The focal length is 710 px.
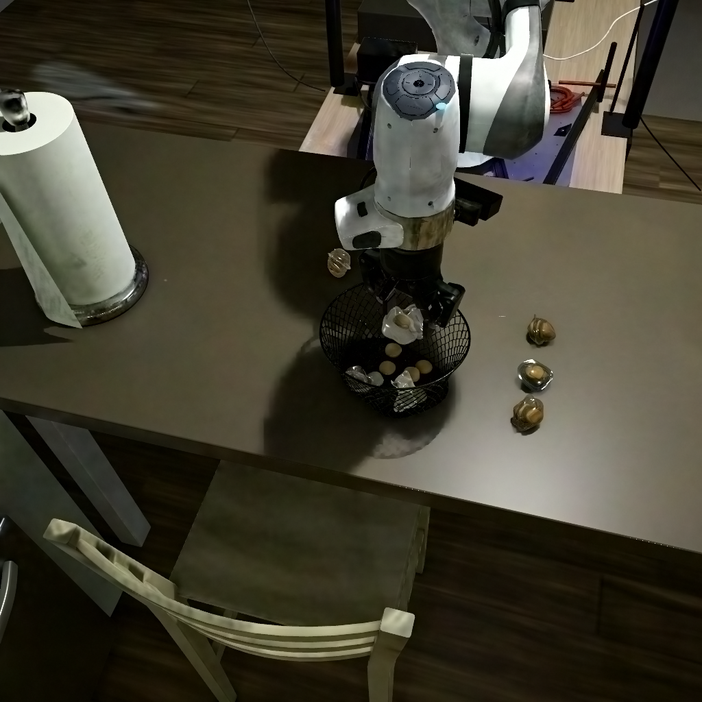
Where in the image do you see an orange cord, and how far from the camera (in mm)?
(564, 110), 1562 mm

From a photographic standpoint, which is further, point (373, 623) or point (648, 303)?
point (648, 303)

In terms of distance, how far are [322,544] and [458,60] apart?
2.556ft

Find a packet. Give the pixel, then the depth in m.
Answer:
[543,375], 0.976 m

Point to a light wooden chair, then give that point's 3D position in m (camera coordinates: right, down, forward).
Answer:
[334, 536], at (-0.027, 0.310, 1.183)

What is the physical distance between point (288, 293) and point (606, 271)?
0.506 metres

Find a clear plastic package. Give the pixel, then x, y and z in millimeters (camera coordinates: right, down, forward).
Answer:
(522,411), at (228, 81, 940)

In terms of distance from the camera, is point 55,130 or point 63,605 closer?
point 55,130

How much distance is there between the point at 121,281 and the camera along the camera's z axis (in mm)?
1105

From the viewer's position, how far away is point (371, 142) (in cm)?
152.8

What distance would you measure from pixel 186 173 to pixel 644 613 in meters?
1.436

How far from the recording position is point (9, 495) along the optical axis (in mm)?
1261

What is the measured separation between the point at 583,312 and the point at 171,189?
0.755m

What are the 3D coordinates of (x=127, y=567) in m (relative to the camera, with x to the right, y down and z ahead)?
(-0.311, 0.301, 0.984)

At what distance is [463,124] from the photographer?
2.407 ft

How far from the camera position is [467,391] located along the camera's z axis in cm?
99.6

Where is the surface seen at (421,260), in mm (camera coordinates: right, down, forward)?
(80, -103, 800)

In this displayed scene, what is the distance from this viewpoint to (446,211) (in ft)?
2.461

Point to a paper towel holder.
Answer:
[139, 286]

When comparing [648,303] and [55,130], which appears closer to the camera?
[55,130]

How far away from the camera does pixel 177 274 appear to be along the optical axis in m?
1.163

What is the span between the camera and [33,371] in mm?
1053

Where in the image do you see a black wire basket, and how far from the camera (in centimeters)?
(387, 411), 97.8 centimeters
